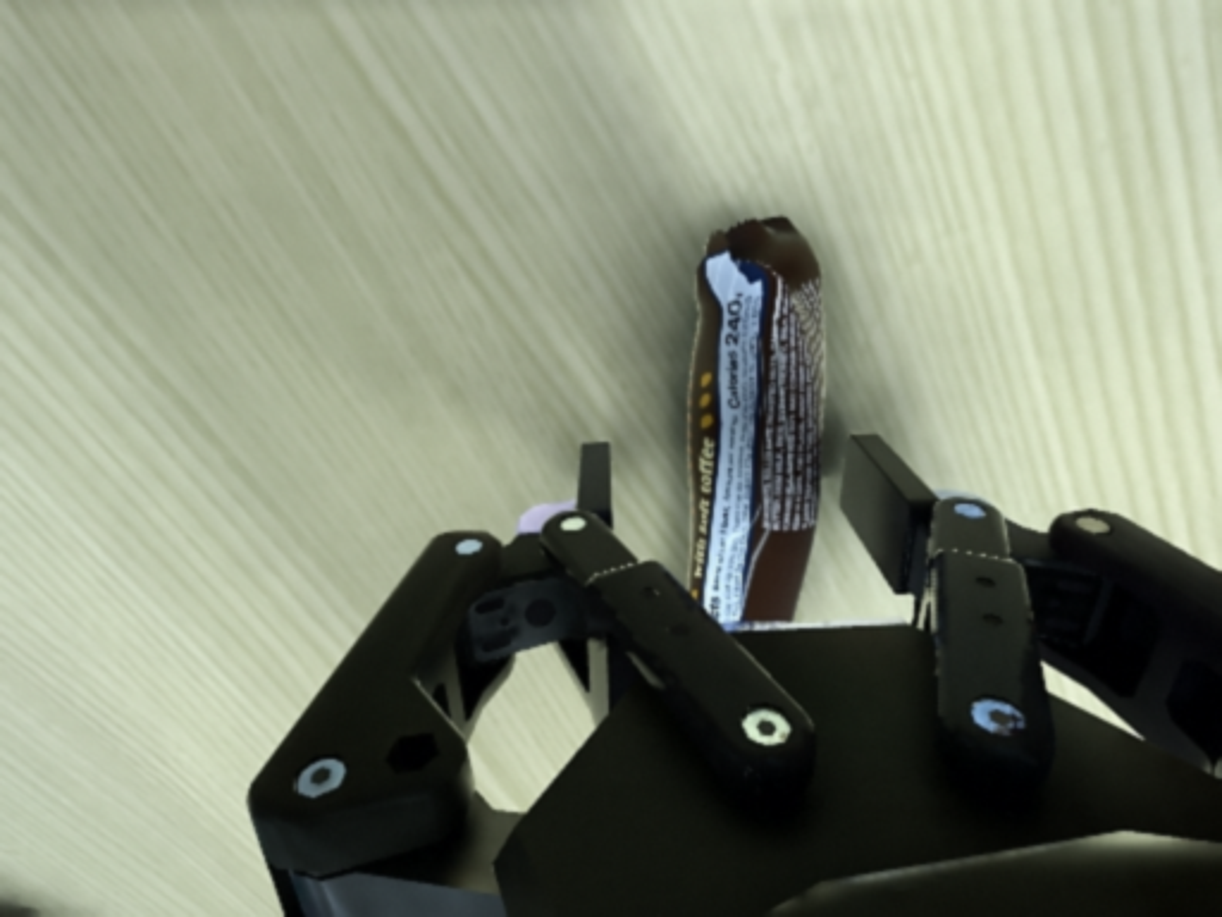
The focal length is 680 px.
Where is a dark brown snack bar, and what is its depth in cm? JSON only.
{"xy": [776, 311], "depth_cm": 13.9}
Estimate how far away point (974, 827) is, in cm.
7.0
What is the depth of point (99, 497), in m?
0.18
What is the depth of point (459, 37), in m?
0.14
